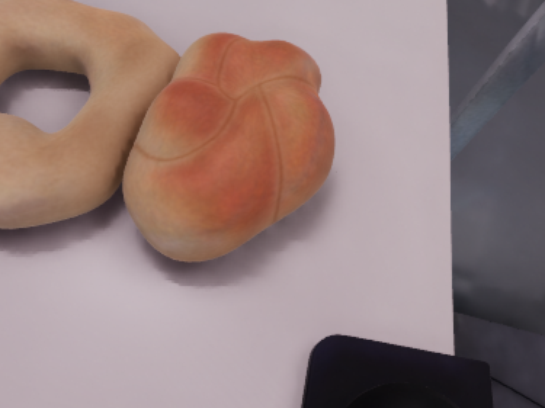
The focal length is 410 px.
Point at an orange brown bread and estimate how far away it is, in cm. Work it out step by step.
Pixel: (263, 147)
Endpoints: (166, 255), (299, 47)
Span in pixels = sqrt((299 - 166)**2 + (255 - 47)**2) = 247 px
Real span ~ 9.3 cm
Depth = focal length * real span / span in pixels = 410 * 9.3 / 247 = 15.4 cm
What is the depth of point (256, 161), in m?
0.139
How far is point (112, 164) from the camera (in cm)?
14.5
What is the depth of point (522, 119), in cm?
147.0
